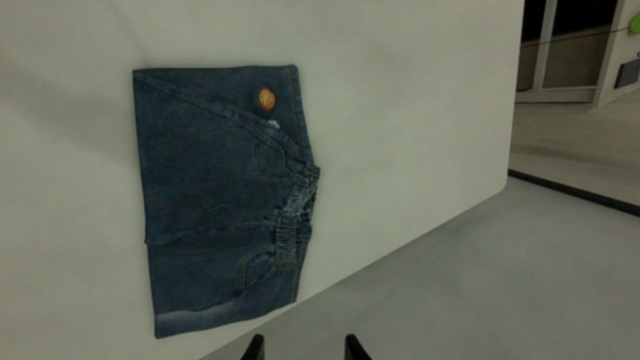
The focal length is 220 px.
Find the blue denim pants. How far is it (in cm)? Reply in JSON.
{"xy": [248, 129], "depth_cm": 30.9}
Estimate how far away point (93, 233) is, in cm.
30.5
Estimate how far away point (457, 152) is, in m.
0.52
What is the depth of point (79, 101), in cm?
26.3
